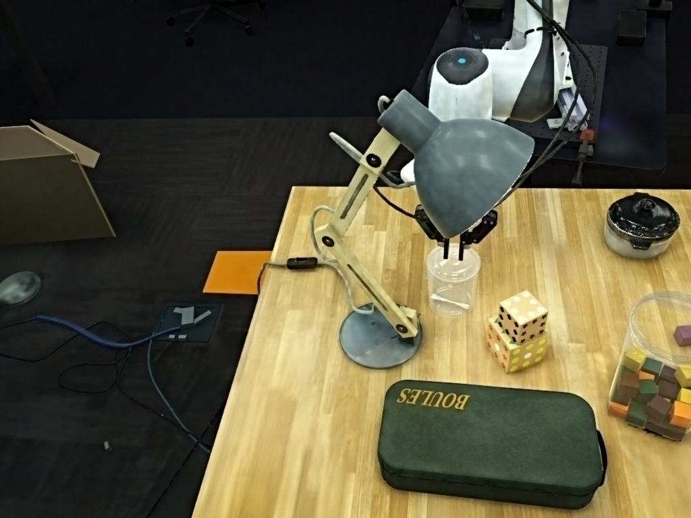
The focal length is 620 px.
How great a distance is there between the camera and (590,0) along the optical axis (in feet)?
6.135

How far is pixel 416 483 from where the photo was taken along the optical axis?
880 mm

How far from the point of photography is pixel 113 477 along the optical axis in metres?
1.776

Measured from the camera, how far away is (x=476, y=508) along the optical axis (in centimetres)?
88.0

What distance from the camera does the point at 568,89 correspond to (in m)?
1.459

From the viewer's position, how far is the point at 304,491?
3.027ft

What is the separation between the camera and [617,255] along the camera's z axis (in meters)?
1.196

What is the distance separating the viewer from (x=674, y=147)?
8.512ft

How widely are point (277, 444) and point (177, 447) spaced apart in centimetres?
96.4

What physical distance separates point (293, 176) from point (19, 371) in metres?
1.306

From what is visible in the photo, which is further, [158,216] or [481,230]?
[158,216]

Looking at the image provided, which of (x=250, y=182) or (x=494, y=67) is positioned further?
(x=250, y=182)

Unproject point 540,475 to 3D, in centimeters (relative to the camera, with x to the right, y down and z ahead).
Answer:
(26.3, 29.1, 83.0)

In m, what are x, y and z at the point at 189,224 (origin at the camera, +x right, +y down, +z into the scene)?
(-0.640, -0.140, 2.540)

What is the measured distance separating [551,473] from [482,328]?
1.053ft

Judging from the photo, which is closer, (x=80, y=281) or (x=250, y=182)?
(x=80, y=281)

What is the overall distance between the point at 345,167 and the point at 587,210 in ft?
5.041
